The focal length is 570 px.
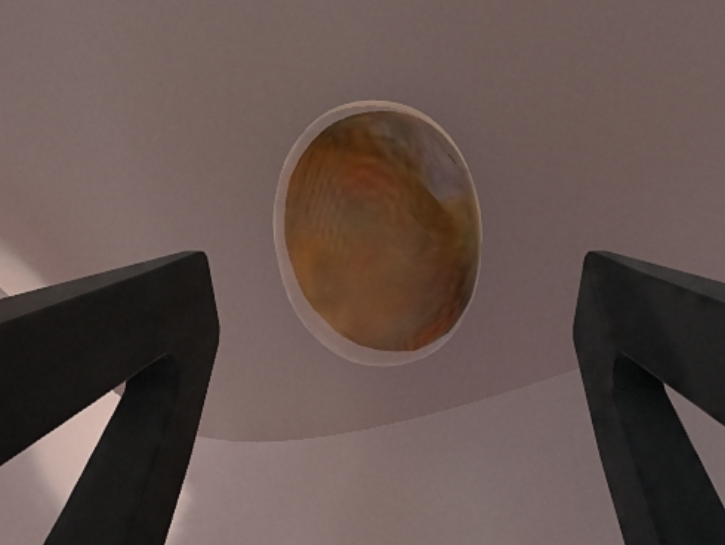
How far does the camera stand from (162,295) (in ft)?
0.21

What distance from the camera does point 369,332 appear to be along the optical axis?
0.294 feet

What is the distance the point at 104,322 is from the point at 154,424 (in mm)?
18

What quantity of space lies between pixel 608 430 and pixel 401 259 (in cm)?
3.4

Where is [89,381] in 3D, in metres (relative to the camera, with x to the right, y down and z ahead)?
(-0.023, 0.009, 0.051)

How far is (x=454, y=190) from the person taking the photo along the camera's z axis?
81mm

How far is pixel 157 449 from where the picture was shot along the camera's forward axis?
0.07 m

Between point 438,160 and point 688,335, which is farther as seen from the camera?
point 438,160

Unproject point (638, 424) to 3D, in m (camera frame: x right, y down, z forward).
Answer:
(0.031, 0.017, 0.062)

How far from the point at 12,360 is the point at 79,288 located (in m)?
0.01

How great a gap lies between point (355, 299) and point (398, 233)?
0.042ft

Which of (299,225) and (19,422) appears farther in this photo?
(299,225)

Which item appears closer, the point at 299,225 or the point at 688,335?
the point at 688,335

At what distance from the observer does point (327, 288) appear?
3.36 inches

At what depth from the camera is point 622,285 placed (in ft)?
0.20

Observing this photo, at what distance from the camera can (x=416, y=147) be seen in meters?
0.08

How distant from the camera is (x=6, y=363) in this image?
4.1 centimetres
